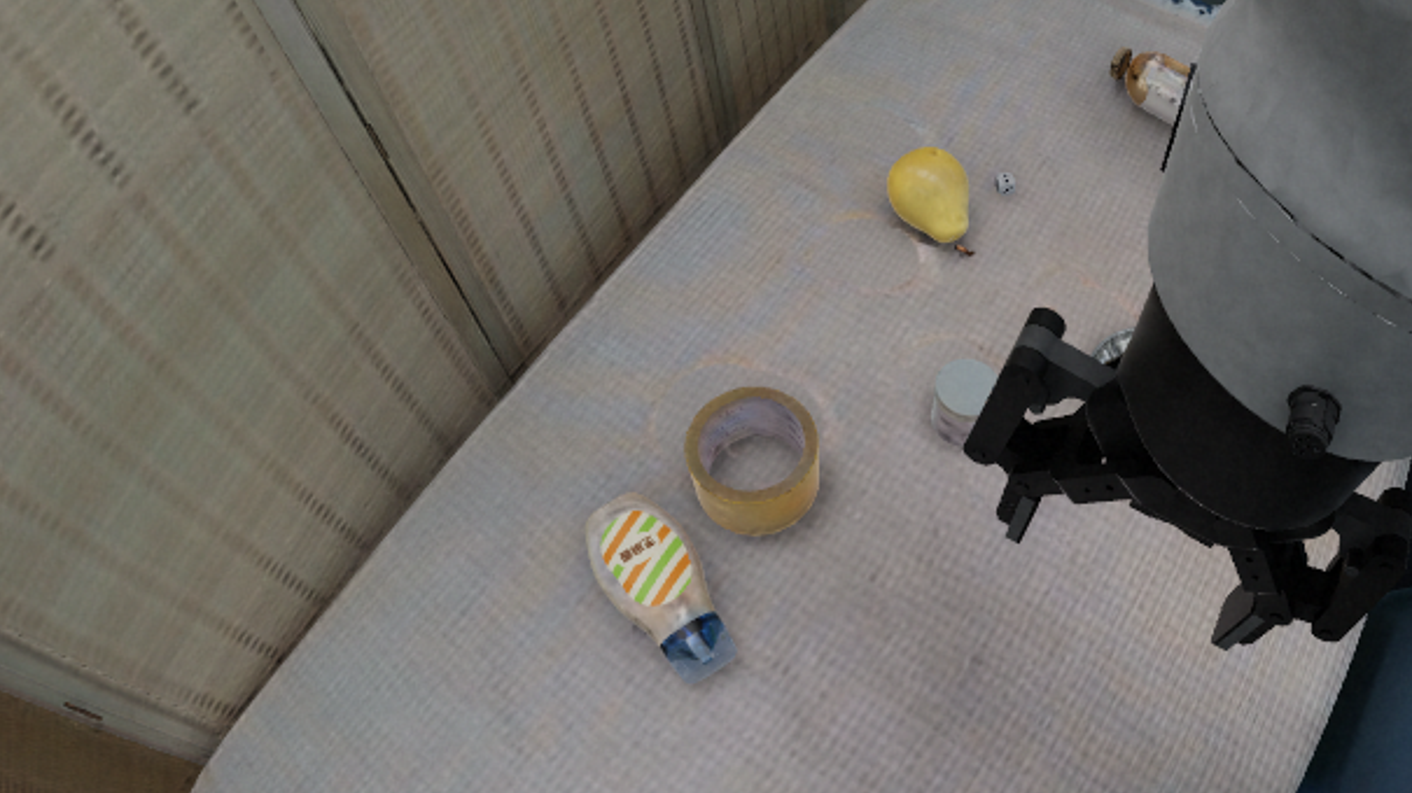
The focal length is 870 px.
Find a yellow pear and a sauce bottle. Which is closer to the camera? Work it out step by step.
Yellow pear: at (918, 194), depth ≈ 67.0 cm
Sauce bottle: at (642, 556), depth ≈ 60.5 cm
Depths: 60.5 < 67.0
Answer: sauce bottle
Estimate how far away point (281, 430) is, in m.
0.666
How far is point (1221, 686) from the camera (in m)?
0.500
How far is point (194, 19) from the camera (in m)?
0.445
